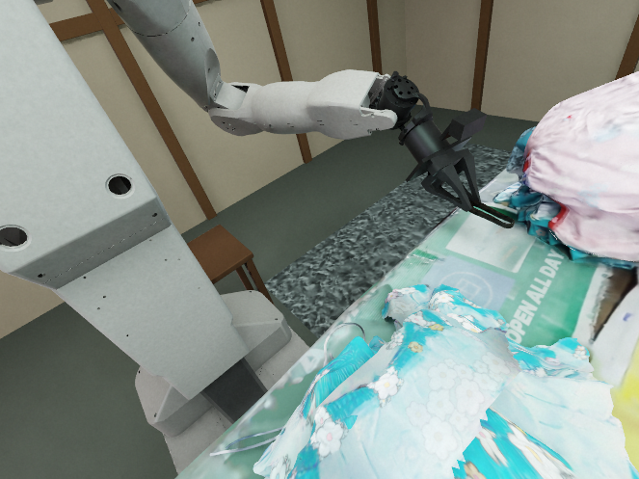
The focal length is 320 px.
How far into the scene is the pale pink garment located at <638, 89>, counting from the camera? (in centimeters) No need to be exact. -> Around 41 centimeters.
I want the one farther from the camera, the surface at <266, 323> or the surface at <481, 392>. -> The surface at <266, 323>.
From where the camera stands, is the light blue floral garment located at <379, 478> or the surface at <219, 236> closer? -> The light blue floral garment located at <379, 478>.
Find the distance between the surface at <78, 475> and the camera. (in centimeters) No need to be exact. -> Around 118 centimeters.
